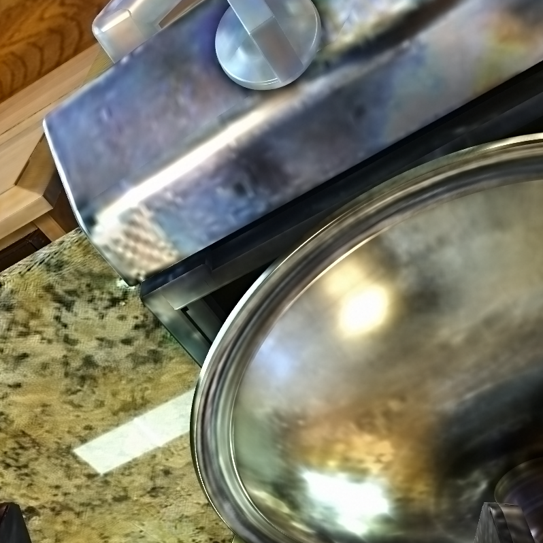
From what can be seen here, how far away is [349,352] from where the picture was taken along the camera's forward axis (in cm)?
22.3

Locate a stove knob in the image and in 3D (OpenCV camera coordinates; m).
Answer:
[271,25], at (0.000, -0.099, 0.247)

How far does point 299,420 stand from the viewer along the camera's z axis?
240 mm

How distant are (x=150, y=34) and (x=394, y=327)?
220 millimetres

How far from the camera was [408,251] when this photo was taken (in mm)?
214

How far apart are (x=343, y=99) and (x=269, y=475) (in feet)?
0.55

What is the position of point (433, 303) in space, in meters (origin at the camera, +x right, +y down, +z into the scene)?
(0.056, 0.011, 0.213)

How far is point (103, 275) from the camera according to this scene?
0.34 metres

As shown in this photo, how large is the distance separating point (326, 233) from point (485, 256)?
5.5 cm

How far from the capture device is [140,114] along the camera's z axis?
0.970 ft

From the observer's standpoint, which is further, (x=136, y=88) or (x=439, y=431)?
(x=136, y=88)

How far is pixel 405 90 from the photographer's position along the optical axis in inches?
10.90

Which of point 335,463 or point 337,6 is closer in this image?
point 335,463

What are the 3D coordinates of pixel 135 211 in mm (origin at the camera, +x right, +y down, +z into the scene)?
(-65, -29, 296)

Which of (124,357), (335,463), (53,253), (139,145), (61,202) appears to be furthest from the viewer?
(61,202)

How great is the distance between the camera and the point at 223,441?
26.6 cm

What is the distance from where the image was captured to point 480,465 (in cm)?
23.6

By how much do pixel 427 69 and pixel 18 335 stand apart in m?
0.26
